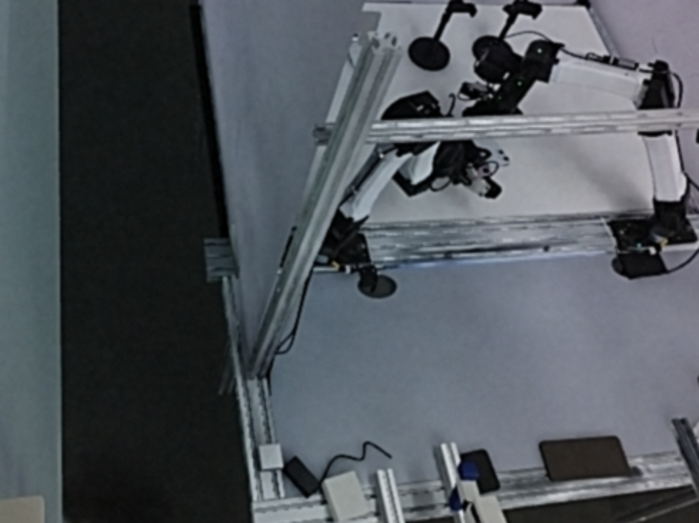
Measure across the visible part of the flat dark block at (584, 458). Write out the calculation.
True size ≈ 7.8 cm
Edge pixels: (583, 437), (586, 479)
Apparent size = √((586 - 583)² + (479 - 437)²) = 42 px
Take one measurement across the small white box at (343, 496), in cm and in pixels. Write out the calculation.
True size ≈ 6.3 cm
Edge pixels: (327, 502), (361, 491)
Apparent size = √((361 - 327)² + (502 - 491)²) = 36 px
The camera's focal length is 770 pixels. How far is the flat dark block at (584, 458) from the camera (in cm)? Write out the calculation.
Depth = focal length · true size / apparent size = 770 · 7.8 / 42 = 143.0 cm
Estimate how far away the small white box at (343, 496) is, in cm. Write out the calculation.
Depth = focal length · true size / apparent size = 770 · 6.3 / 36 = 134.8 cm
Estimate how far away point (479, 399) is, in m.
1.51
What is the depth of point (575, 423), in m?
1.51
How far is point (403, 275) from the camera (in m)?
1.65
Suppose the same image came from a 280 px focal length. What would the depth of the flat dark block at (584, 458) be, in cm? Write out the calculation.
Depth = focal length · true size / apparent size = 280 · 7.8 / 42 = 52.0 cm
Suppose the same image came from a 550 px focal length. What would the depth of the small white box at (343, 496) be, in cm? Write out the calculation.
Depth = focal length · true size / apparent size = 550 · 6.3 / 36 = 96.2 cm
